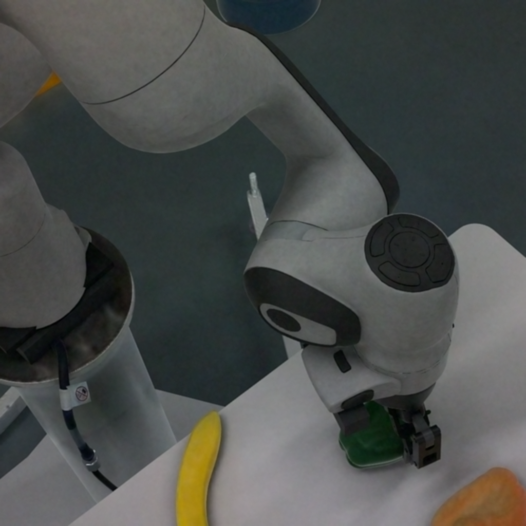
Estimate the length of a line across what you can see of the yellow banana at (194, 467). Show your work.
Real span ≈ 3.5 cm
Opposite edges: (180, 465), (212, 470)
Span in the image = sqrt((212 - 180)^2 + (470 - 465)^2) = 32 px
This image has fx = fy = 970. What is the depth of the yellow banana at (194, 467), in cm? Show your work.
Depth = focal length * real span / span in the image = 970 * 3.5 / 32 = 106.1 cm
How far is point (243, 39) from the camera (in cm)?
70.2
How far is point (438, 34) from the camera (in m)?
2.48
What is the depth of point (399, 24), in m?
2.50
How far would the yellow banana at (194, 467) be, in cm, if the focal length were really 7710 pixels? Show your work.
Depth = focal length * real span / span in the image = 7710 * 3.5 / 32 = 843.3 cm
